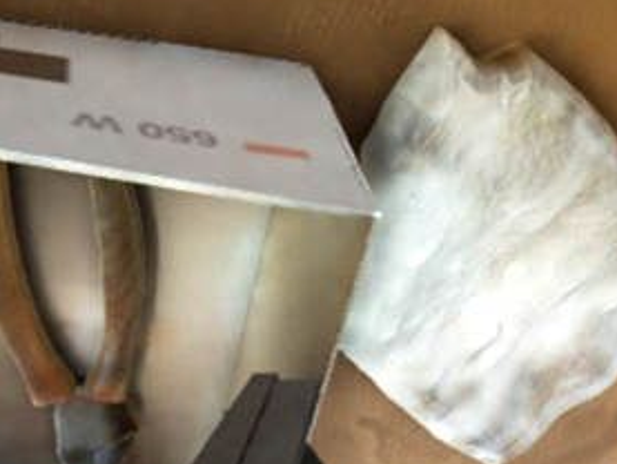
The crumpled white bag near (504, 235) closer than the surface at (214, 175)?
no
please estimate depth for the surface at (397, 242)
293mm
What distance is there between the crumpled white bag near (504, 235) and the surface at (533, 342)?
66mm
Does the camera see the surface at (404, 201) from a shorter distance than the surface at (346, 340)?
yes
